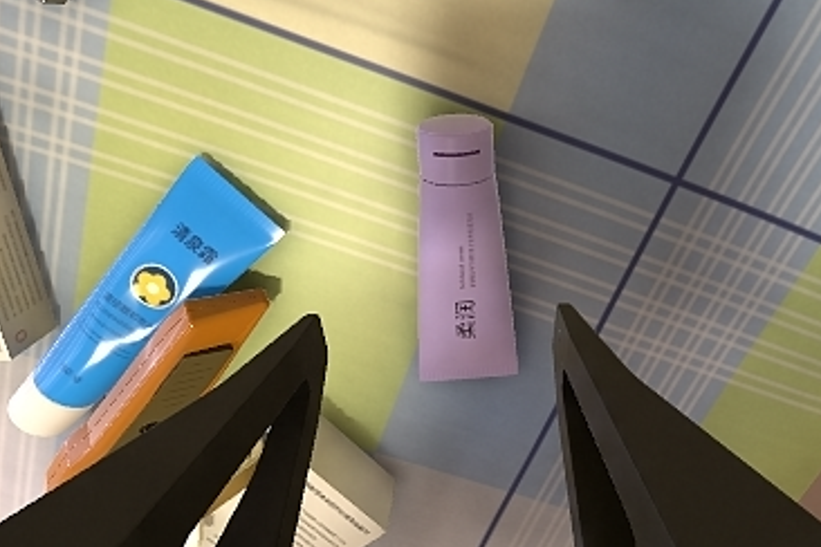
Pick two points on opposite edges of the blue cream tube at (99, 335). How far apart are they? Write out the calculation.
Physical size ~ 14.0 cm
Edge pixels: (13, 422), (242, 194)
Apparent size = sqrt((242 - 13)**2 + (422 - 194)**2) = 323 px
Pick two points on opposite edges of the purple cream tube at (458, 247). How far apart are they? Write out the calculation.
Physical size ~ 3.4 cm
Edge pixels: (419, 247), (504, 247)
Apparent size = 504 - 419 = 85 px
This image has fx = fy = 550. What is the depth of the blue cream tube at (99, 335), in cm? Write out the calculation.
Distance from the camera = focal length * physical size / apparent size = 550 * 14.0 / 323 = 23.8 cm
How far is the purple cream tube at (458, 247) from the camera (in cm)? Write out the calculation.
Distance from the camera = focal length * physical size / apparent size = 550 * 3.4 / 85 = 22.0 cm
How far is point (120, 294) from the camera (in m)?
0.22
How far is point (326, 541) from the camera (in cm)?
25.6
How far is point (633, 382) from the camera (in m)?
0.09
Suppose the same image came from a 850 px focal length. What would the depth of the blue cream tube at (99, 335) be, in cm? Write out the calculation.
Distance from the camera = focal length * physical size / apparent size = 850 * 14.0 / 323 = 36.8 cm
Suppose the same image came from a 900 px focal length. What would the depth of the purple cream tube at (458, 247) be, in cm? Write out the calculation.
Distance from the camera = focal length * physical size / apparent size = 900 * 3.4 / 85 = 36.0 cm
